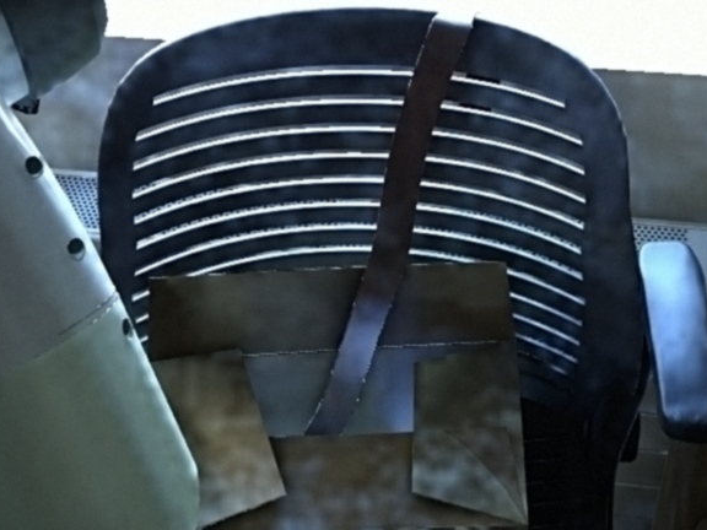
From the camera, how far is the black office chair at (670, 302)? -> About 4.2 ft.
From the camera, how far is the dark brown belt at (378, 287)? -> About 4.4 ft.
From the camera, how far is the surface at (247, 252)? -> About 4.6 ft.
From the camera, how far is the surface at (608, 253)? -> About 4.3 ft.
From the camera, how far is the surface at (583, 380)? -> About 4.7 ft.
